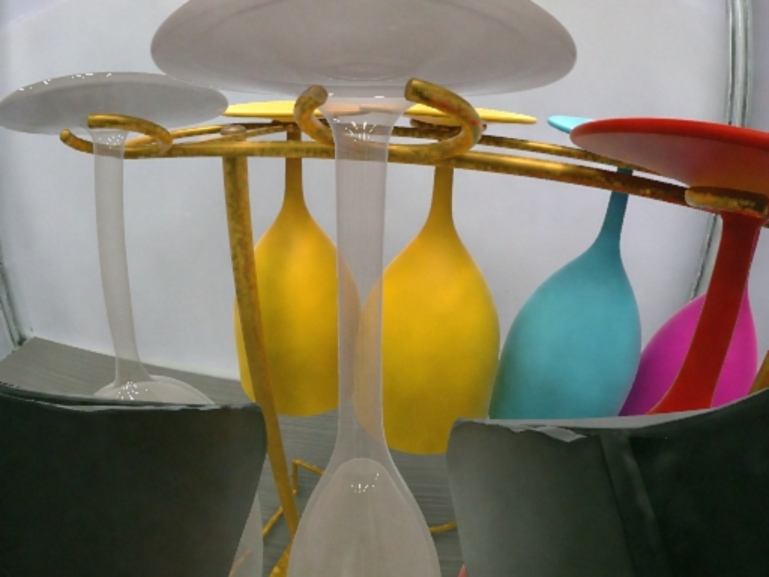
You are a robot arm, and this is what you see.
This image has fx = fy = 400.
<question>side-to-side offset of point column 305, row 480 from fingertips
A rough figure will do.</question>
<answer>Left by 3 inches</answer>
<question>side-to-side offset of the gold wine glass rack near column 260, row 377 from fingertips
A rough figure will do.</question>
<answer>Left by 2 inches</answer>
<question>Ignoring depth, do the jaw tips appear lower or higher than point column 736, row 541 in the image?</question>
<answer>Higher</answer>
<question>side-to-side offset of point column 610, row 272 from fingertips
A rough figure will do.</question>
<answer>Right by 4 inches</answer>
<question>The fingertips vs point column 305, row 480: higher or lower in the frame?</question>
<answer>Higher</answer>
